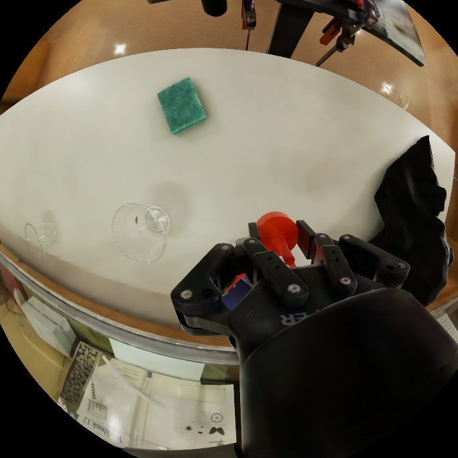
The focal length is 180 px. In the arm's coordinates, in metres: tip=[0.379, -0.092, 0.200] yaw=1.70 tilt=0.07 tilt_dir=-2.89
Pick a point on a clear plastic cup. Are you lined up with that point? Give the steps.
Clear plastic cup: at (133, 232)
Spot straight below the gripper: (259, 202)
Offset right in the picture ≈ -0.217 m
Offset up in the picture ≈ -0.034 m
Picture right, in the arm's axes = (cos(yaw), sin(yaw)) = (cos(1.70), sin(1.70)) = (-0.129, 0.992)
Picture up, in the arm's axes = (-sin(yaw), cos(yaw)) = (-0.992, -0.129)
Move = offset right × picture right + offset up × picture up = -0.217 × (-0.129, 0.992) + (-0.034) × (-0.992, -0.129) = (0.062, -0.211) m
Goal = tip + move = (0.379, -0.092) + (0.062, -0.211) = (0.441, -0.303) m
Distance to move = √(0.062² + (-0.211)²) = 0.220 m
Lined up (within 0.02 m)? 0.220 ≥ 0.02, so no
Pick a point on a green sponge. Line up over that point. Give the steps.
Green sponge: at (176, 108)
Spot straight below the gripper: (259, 202)
Offset right in the picture ≈ -0.124 m
Offset up in the picture ≈ 0.160 m
Picture right, in the arm's axes = (cos(yaw), sin(yaw)) = (cos(1.70), sin(1.70)) = (-0.129, 0.992)
Picture up, in the arm's axes = (-sin(yaw), cos(yaw)) = (-0.992, -0.129)
Move = offset right × picture right + offset up × picture up = -0.124 × (-0.129, 0.992) + 0.160 × (-0.992, -0.129) = (-0.143, -0.144) m
Goal = tip + move = (0.379, -0.092) + (-0.143, -0.144) = (0.236, -0.236) m
Distance to move = √((-0.143)² + (-0.144)²) = 0.203 m
Lined up to begin with (within 0.02 m)? 0.203 ≥ 0.02, so no
